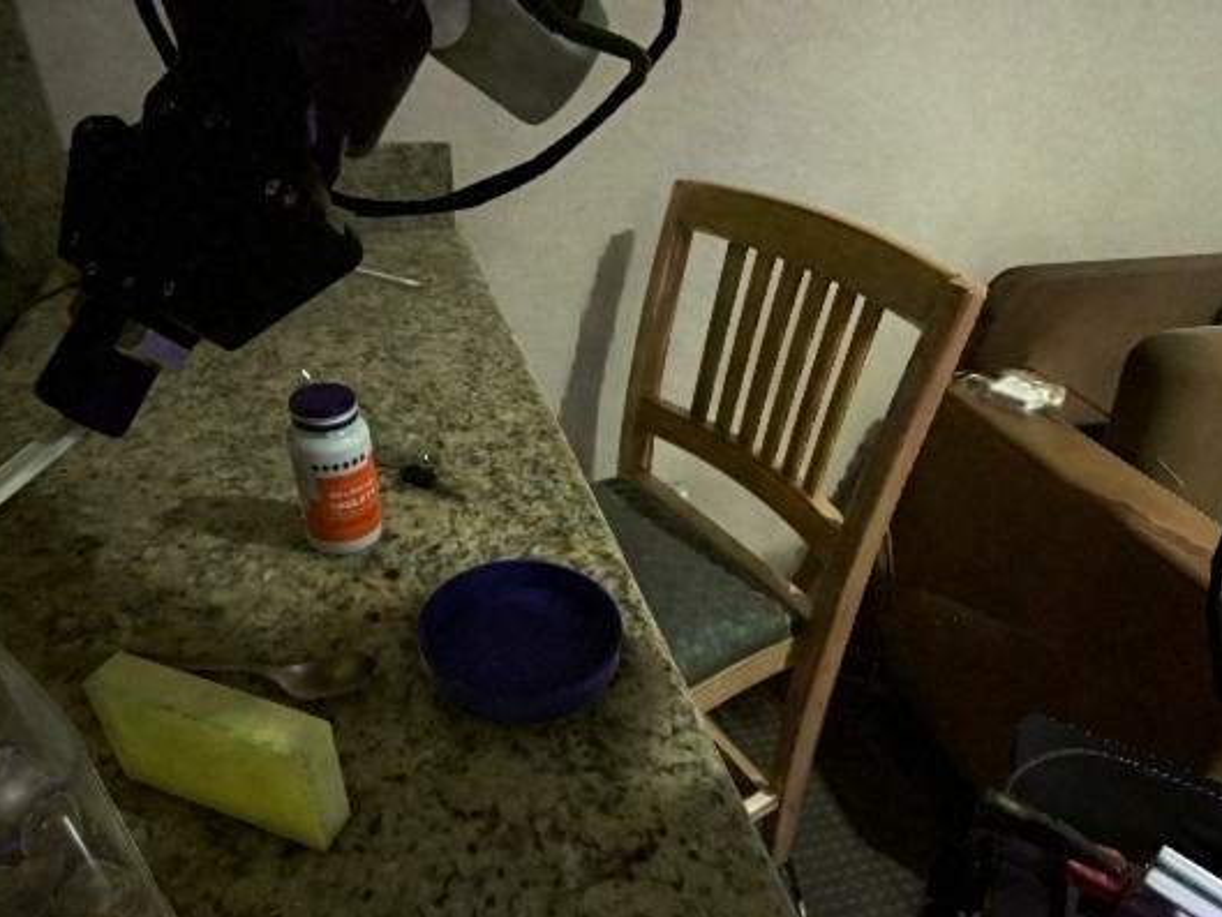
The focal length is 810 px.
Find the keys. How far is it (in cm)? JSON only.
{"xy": [412, 470], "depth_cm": 61.2}
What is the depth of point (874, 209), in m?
1.271
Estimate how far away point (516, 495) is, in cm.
60.3
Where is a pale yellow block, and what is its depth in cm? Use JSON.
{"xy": [232, 763], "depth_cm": 35.2}
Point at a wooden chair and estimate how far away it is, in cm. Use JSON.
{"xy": [714, 647], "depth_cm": 97.8}
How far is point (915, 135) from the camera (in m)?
1.215
